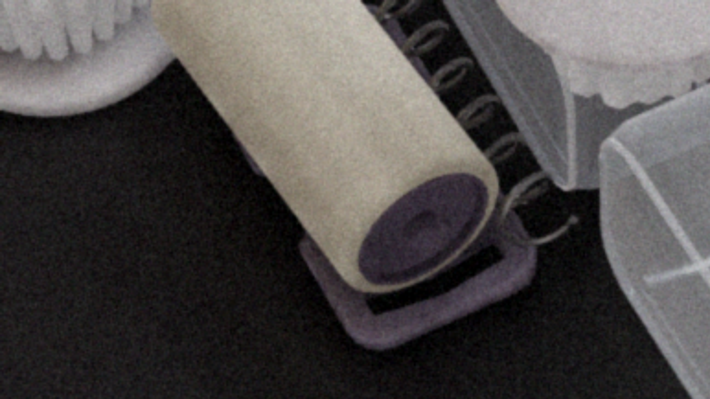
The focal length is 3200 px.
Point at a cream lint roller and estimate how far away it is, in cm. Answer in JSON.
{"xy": [376, 131], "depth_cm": 50.2}
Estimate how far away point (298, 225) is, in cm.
53.5
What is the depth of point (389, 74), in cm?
50.9
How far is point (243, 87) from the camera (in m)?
0.515
